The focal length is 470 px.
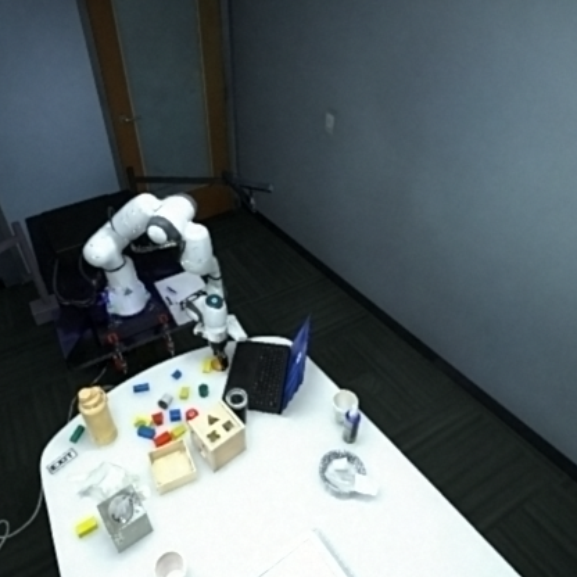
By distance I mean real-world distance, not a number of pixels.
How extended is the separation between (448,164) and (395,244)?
2.019 ft

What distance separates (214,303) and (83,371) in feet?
4.893

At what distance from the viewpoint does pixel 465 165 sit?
2193 millimetres

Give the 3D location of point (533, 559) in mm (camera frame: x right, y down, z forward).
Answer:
(984, 1118, 2151)

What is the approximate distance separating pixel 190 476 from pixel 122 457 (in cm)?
27.2

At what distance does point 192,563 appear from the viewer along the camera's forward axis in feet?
4.598

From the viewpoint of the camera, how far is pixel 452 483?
2.377 metres

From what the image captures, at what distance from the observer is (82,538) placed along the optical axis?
1427 mm

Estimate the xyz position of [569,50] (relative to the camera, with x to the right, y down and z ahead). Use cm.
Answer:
(92.9, -82.3, 168.6)

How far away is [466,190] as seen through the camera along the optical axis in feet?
7.354

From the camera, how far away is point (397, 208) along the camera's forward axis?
2640mm

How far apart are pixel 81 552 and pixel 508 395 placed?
81.68 inches

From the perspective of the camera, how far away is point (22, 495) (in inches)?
86.25

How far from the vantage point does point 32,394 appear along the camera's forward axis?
2.610m
